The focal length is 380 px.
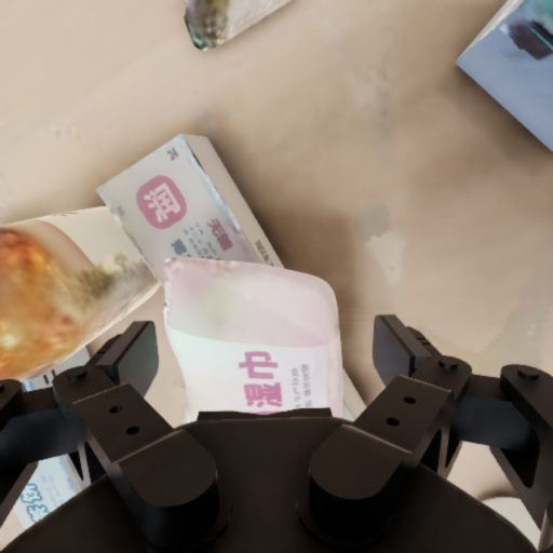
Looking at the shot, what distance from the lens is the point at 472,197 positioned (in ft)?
0.709

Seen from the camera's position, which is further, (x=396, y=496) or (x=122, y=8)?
(x=122, y=8)

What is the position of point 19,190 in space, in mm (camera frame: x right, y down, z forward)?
(-175, -59, 258)

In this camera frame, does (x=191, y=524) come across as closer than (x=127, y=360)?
Yes

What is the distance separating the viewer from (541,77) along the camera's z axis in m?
0.153

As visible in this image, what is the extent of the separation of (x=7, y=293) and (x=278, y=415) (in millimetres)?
124

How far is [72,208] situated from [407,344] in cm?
23.5

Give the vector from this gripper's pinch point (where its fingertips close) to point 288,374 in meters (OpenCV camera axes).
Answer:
(0.011, 0.027, 0.041)

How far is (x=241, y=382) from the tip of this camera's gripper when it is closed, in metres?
0.057

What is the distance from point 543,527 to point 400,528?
32mm

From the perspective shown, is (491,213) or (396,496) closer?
(396,496)

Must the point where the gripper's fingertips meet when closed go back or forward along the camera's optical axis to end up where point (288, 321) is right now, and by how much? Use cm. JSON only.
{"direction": "forward", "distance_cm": 2.9}

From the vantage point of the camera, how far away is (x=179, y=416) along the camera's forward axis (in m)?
0.292

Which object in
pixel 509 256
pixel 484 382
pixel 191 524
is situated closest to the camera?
pixel 191 524

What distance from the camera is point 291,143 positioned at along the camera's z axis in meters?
0.223

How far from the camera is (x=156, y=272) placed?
0.705 feet

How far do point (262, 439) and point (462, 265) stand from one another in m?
0.193

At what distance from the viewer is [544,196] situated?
210mm

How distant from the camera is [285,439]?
0.255 feet

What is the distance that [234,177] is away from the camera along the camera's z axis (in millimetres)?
233

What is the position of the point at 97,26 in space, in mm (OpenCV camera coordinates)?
(-104, -146, 220)

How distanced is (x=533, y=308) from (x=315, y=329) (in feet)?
0.466

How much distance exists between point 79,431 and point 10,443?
28 mm

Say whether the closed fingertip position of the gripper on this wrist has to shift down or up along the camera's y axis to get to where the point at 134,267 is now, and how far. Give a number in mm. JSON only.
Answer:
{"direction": "up", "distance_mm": 29}

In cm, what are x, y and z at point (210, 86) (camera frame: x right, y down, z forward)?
(-3.9, -11.1, 22.1)

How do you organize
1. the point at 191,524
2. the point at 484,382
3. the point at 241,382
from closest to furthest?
the point at 191,524 < the point at 484,382 < the point at 241,382

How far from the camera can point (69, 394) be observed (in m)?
0.093
